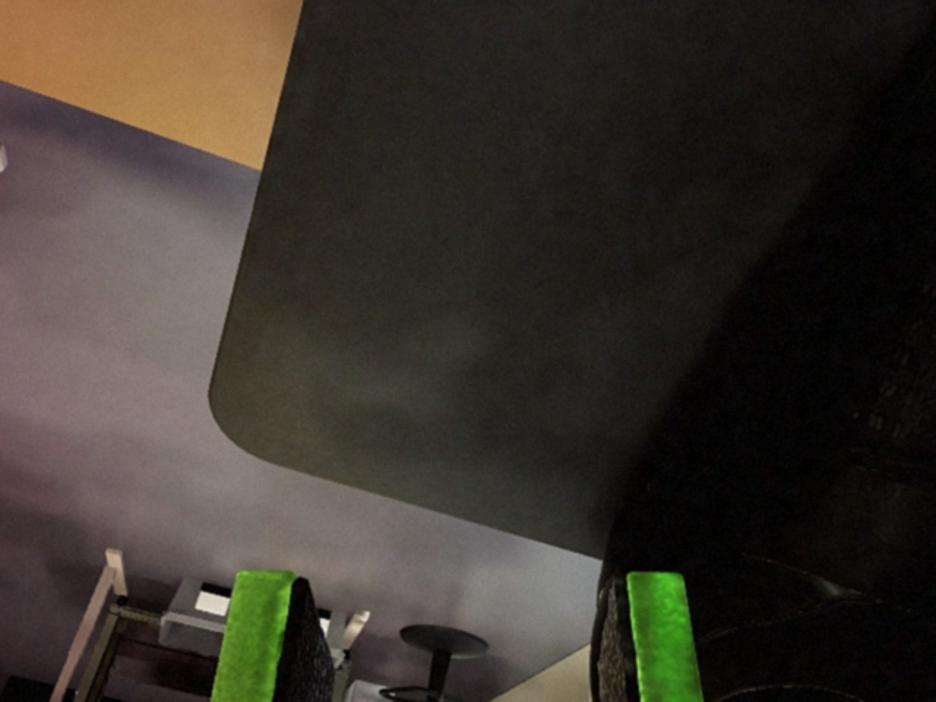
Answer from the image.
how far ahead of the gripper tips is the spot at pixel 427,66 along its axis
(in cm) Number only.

11.2

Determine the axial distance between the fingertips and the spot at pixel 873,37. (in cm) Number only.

10.7

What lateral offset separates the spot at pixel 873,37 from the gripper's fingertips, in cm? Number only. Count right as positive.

7.8

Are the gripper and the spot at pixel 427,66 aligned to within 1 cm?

No

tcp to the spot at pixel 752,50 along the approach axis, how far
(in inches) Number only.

4.3

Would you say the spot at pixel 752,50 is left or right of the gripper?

right

